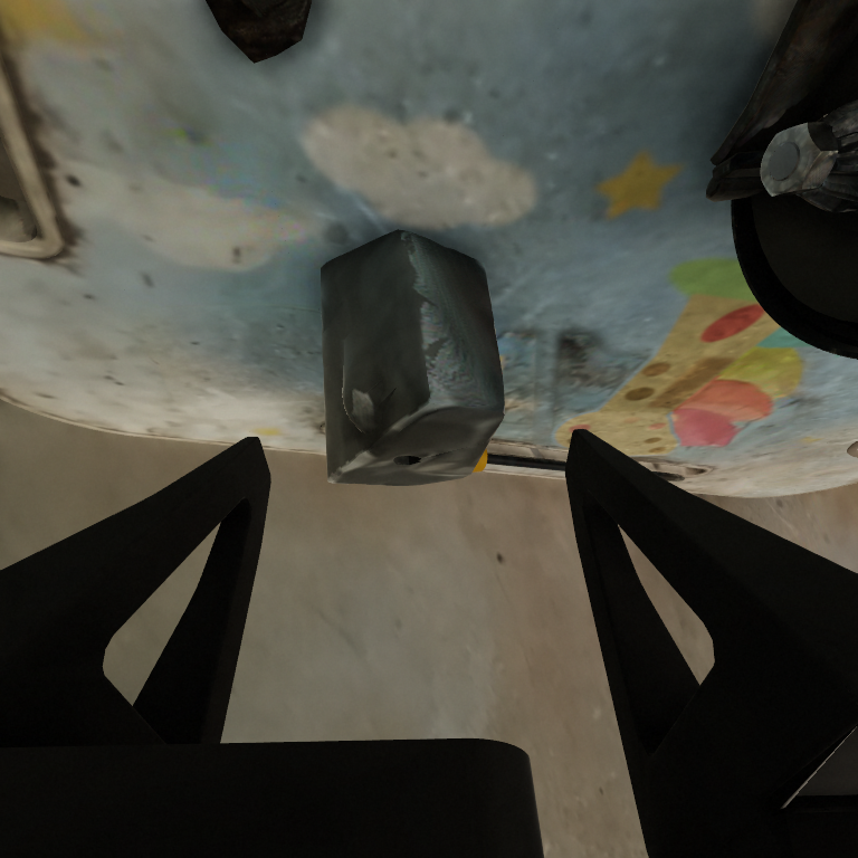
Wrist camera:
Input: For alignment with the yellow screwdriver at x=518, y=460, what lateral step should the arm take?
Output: Right by 2.4 in.
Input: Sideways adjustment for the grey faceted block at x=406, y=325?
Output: Left by 0.1 in.
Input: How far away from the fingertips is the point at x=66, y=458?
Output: Around 9.7 in.
